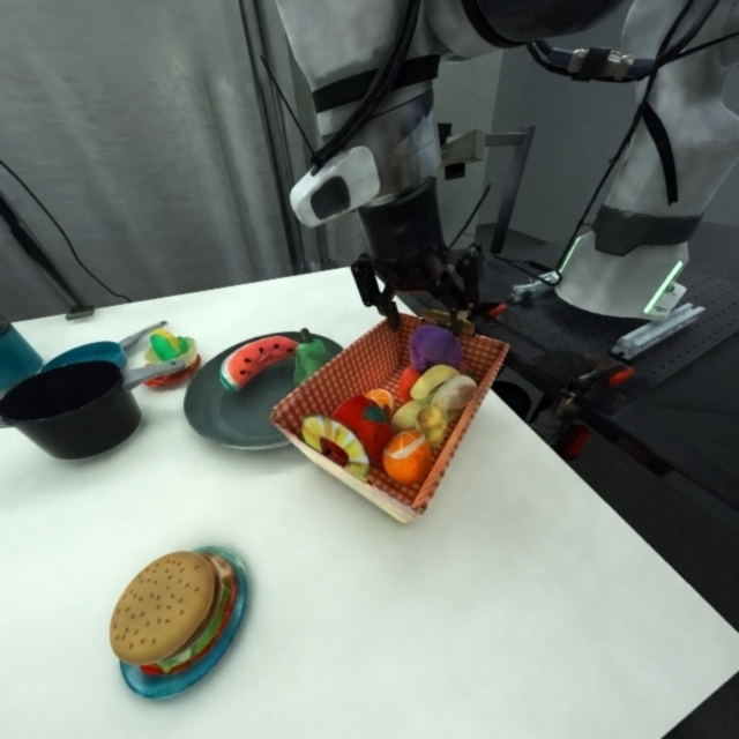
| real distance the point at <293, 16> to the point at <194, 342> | 0.465 m. |
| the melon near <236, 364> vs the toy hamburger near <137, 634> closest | The toy hamburger. |
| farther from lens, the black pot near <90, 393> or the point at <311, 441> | The black pot near <90, 393>. |
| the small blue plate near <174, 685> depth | 0.210 m. |
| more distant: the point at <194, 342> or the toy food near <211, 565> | The point at <194, 342>. |
